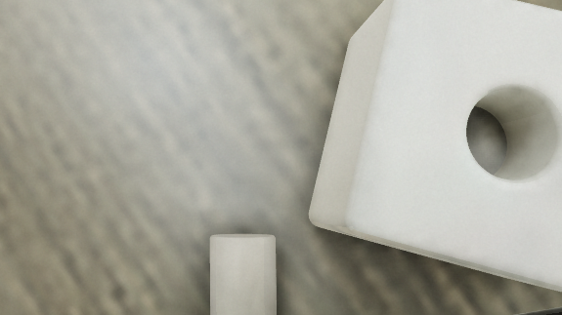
Query: Quick check: how far is the light wooden block at 527,185 from the wooden dowel at 253,266?
Result: 35 millimetres
Query: What is the distance between the camera and the spot at 483,112?
Result: 92 millimetres
Query: Is it more than 200 millimetres from the camera to the wooden dowel at 253,266? (yes/no)
Result: No
Query: The light wooden block at 527,185 is how far from the camera?
Result: 78 millimetres
